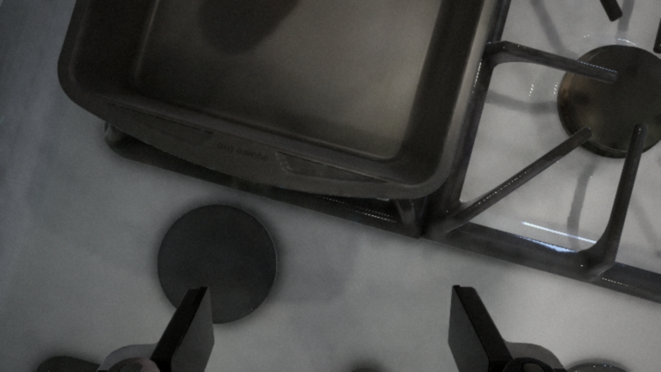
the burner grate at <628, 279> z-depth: 33.1 cm
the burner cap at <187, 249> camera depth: 33.1 cm
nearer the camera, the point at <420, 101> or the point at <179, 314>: the point at <179, 314>
